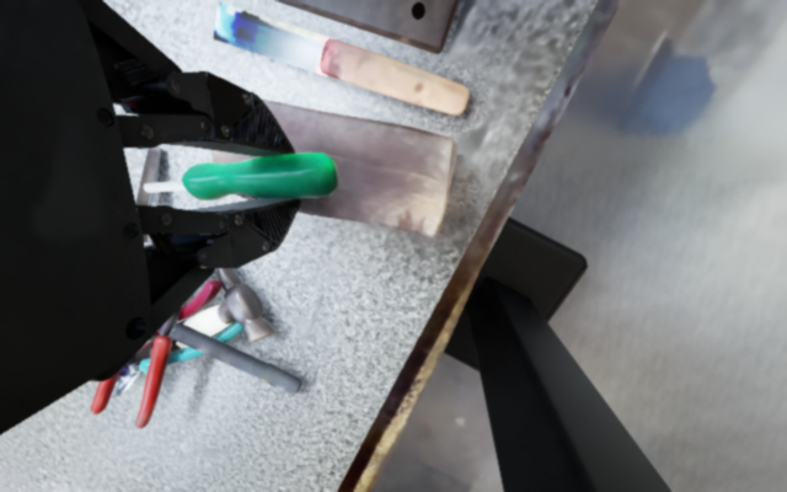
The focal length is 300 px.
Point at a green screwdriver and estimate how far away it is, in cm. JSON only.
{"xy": [260, 178], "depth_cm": 16.8}
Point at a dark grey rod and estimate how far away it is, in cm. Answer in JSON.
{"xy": [186, 337], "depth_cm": 29.6}
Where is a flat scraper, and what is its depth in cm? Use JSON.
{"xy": [314, 49], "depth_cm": 25.5}
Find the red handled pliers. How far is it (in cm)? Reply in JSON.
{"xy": [198, 305], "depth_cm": 29.8}
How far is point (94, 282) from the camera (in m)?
0.060
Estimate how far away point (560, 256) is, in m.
1.004
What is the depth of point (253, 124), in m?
0.140
